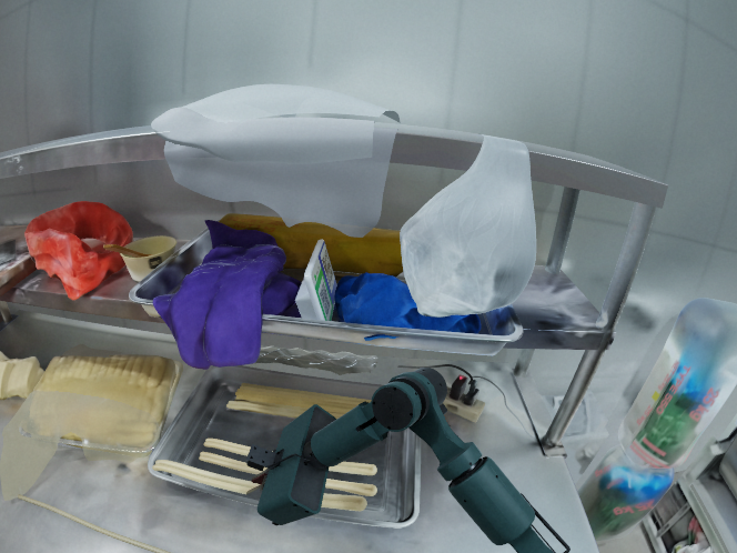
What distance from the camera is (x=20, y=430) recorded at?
0.530 metres

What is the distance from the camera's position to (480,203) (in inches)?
16.69

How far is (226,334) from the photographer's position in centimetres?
45.3

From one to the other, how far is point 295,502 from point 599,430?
93.1 cm

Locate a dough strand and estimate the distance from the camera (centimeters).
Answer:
(239,486), 47.7 centimeters

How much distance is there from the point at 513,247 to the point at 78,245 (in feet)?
2.514

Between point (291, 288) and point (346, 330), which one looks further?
point (291, 288)

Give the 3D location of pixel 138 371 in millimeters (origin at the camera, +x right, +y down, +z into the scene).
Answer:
(-526, 209, 730)

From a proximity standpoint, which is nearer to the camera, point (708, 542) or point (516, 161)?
point (516, 161)

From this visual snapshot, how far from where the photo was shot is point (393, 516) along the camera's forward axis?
0.556 meters

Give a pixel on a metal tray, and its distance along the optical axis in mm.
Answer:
(497,332), 528 mm

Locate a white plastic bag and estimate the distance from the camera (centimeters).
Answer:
[475, 271], 42.4 centimeters

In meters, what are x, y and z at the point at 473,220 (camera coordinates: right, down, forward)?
(0.120, -0.065, 0.421)

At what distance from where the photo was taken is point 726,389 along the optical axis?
0.727 meters

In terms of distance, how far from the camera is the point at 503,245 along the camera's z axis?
0.424m

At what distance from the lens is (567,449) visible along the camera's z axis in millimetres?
891

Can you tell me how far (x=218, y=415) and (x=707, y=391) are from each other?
130.7 centimetres

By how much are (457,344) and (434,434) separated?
0.470 ft

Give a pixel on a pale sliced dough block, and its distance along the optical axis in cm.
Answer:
(109, 415), 58.1 cm

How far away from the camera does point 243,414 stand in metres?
0.747

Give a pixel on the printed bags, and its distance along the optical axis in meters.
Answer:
[713, 362], 0.709 meters

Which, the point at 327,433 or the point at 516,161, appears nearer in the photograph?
the point at 327,433

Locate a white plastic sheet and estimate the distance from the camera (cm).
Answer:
(258,159), 40.6 cm
